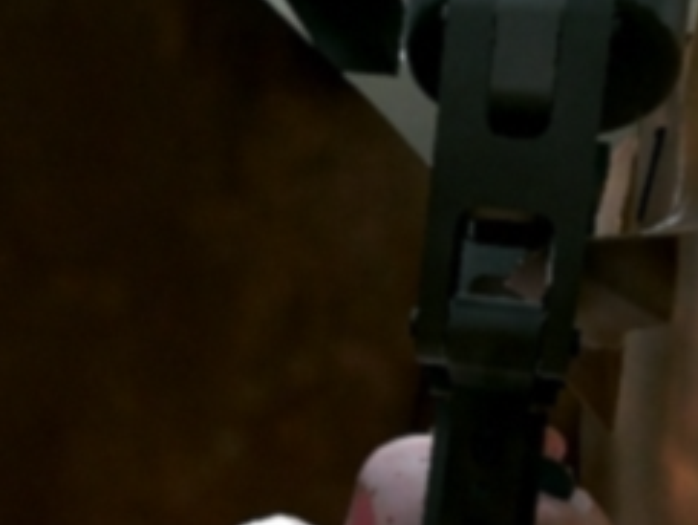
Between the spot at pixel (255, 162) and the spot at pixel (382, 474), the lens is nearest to the spot at pixel (382, 474).
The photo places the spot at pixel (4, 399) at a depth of 10 centimeters.
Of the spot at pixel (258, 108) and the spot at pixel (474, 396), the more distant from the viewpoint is the spot at pixel (258, 108).
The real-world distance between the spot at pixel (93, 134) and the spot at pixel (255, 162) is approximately 5 centimeters.
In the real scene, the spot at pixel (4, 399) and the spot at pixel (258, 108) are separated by 10 centimeters, point to point.
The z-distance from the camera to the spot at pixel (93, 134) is 12 centimeters.
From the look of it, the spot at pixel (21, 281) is 10 centimeters from the camera.
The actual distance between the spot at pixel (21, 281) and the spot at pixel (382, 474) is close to 8 centimeters.
